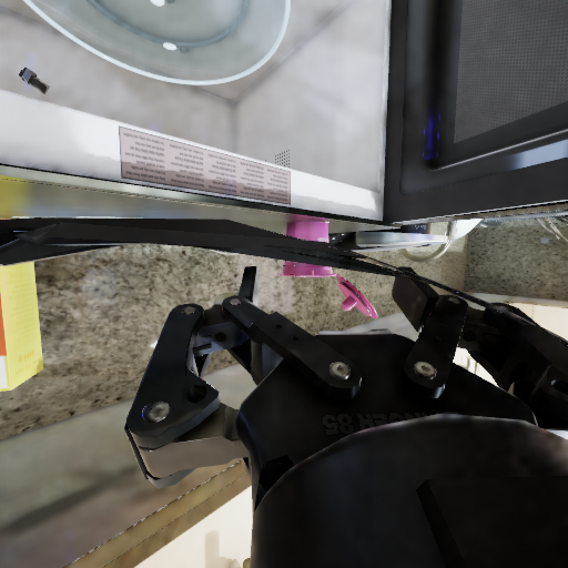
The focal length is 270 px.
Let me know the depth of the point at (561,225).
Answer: 144.6 cm
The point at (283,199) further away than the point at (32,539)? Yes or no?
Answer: no
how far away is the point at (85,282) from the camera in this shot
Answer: 42.4 cm
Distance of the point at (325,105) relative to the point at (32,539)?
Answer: 52.8 cm
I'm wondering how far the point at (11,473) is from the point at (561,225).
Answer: 222.1 cm
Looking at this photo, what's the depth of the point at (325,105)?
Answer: 31.1 cm
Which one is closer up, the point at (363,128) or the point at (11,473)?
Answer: the point at (363,128)
